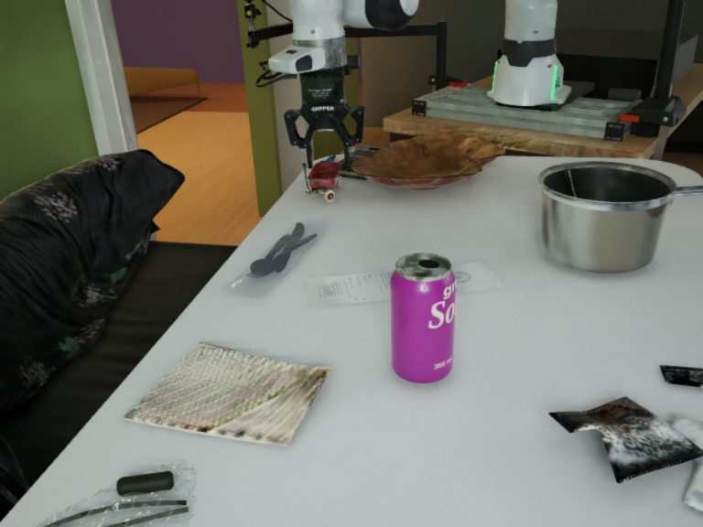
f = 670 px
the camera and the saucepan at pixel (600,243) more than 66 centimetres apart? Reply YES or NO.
YES.
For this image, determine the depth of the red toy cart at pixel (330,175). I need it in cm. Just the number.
123
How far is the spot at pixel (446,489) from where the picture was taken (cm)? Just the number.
55
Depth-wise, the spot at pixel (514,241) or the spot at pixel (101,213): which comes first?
spot at pixel (514,241)
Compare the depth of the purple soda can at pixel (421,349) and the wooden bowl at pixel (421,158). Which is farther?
wooden bowl
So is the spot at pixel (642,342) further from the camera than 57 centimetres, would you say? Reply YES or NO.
YES.
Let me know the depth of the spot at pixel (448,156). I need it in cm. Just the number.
131
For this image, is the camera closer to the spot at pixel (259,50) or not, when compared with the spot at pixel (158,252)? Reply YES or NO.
NO.
